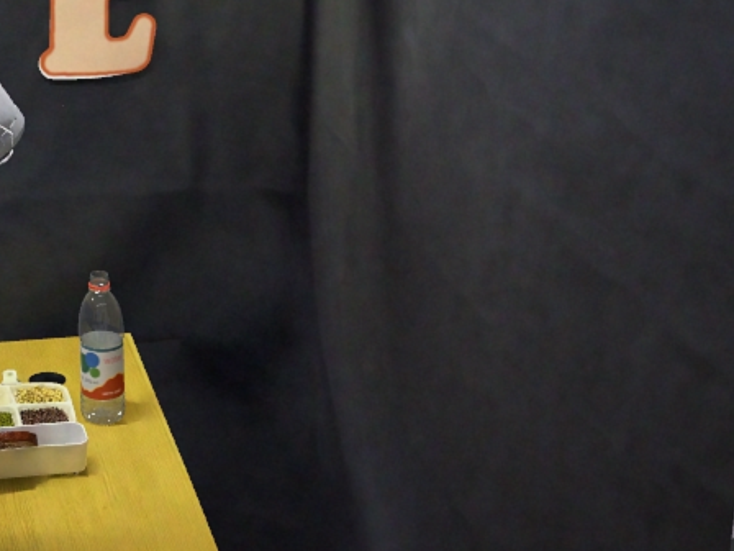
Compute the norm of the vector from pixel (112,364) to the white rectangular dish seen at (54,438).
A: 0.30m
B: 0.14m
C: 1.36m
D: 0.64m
B
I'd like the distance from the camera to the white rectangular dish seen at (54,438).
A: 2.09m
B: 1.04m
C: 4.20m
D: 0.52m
C
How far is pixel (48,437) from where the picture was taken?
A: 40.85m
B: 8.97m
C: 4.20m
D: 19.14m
C
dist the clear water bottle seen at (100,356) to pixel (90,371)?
0.03m.
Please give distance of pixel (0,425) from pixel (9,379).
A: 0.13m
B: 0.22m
A
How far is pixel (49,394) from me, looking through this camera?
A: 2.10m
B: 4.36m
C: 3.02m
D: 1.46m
B
